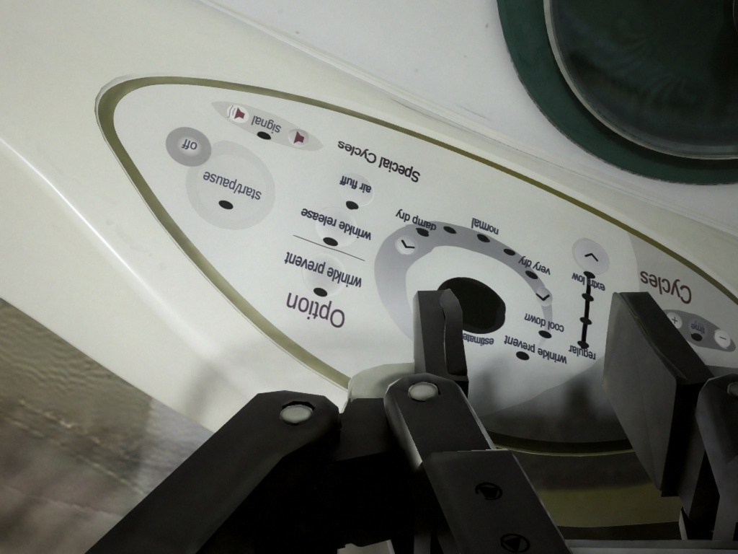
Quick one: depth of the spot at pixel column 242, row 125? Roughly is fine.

37 centimetres

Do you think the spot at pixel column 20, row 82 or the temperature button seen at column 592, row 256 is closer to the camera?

The spot at pixel column 20, row 82

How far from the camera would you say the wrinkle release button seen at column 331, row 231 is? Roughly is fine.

37 centimetres

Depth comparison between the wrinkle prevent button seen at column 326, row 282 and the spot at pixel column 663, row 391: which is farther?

The wrinkle prevent button seen at column 326, row 282

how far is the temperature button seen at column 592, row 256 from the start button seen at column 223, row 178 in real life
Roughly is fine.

19 centimetres

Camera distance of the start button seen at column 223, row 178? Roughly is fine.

36 centimetres

